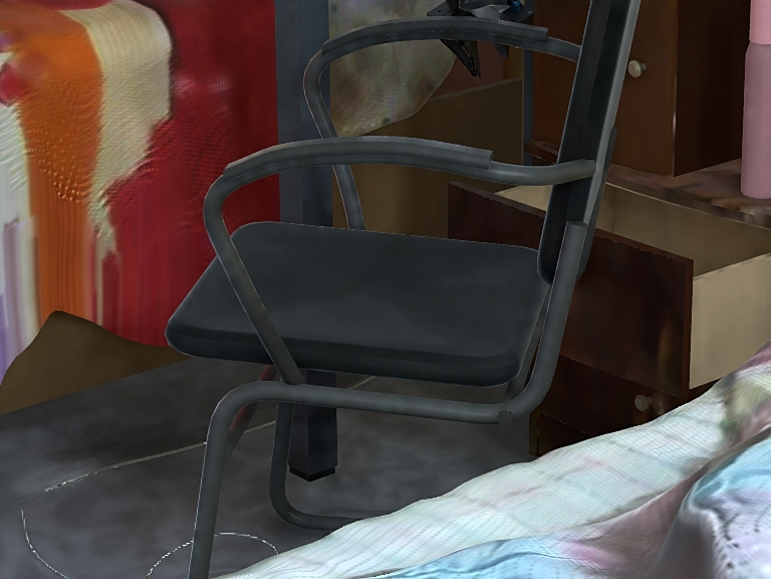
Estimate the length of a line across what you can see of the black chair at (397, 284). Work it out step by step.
True span ≈ 40.3 cm
Edges: (204, 226), (562, 334)
Span in pixels = √((562 − 204)² + (334 − 226)²) = 374 px
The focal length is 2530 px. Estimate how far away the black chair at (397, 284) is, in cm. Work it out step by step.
Depth = focal length × true span / span in pixels = 2530 × 40.3 / 374 = 272.6 cm
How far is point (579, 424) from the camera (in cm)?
349.9
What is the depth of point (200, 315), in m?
2.867
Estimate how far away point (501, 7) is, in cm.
320.6
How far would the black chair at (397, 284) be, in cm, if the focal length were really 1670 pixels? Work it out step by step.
Depth = focal length × true span / span in pixels = 1670 × 40.3 / 374 = 179.9 cm
